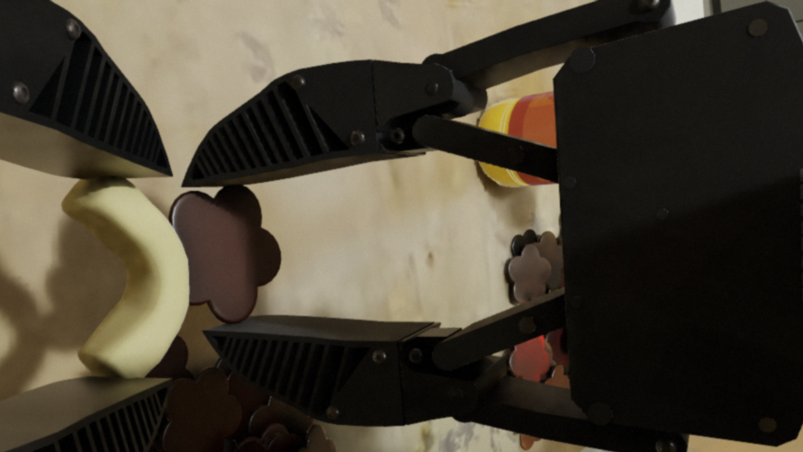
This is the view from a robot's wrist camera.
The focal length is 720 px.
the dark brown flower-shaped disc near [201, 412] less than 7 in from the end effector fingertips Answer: Yes.
